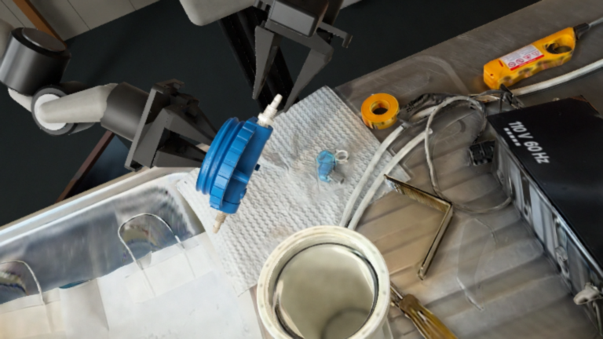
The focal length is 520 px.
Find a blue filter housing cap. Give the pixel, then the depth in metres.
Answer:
(223, 184), 0.529 metres

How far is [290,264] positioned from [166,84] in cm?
24.1

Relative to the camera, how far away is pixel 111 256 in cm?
88.1

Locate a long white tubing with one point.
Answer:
(385, 143)

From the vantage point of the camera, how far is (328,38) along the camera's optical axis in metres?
0.550

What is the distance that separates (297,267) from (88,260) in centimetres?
53.5

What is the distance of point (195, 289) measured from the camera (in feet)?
2.751

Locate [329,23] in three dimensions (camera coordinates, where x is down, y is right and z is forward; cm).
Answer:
(-14.8, 2.8, 51.9)

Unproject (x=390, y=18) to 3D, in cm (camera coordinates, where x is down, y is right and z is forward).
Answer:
(-62.7, 37.0, 213.7)

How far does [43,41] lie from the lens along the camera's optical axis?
1.850 feet

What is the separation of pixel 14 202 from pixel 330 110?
5.936 feet

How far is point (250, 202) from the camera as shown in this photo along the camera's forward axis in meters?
0.708

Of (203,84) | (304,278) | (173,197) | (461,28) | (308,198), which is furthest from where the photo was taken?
(203,84)

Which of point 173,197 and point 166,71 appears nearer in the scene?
point 173,197

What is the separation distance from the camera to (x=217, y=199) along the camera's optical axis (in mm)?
544

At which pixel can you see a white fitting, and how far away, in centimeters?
(271, 110), 55.6 centimeters

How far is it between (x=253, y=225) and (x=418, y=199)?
0.219m

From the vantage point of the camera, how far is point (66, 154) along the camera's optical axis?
2.167 m

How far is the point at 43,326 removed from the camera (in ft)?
2.755

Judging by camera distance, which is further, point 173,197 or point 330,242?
point 173,197
